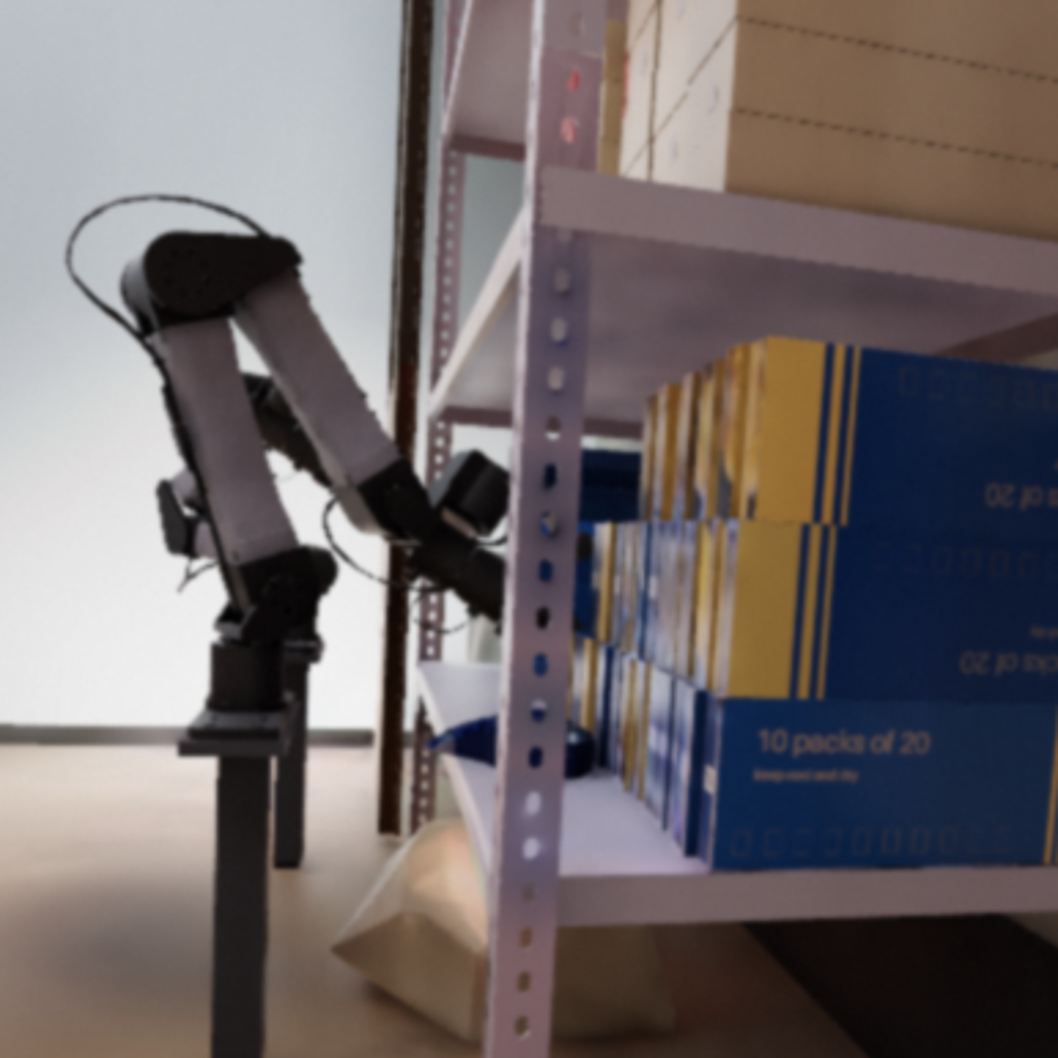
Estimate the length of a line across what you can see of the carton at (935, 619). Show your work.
True size ≈ 9.9 cm
Edge pixels: (930, 701), (942, 533)
Size in pixels = √((942 − 930)² + (701 − 533)²) = 168 px
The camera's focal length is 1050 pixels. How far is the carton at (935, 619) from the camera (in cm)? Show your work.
Depth = focal length × true size / size in pixels = 1050 × 9.9 / 168 = 61.9 cm
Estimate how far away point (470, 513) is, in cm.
100.4
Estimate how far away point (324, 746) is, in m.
2.391
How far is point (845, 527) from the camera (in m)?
0.596
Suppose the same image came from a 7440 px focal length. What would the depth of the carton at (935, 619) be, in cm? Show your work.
Depth = focal length × true size / size in pixels = 7440 × 9.9 / 168 = 438.4 cm
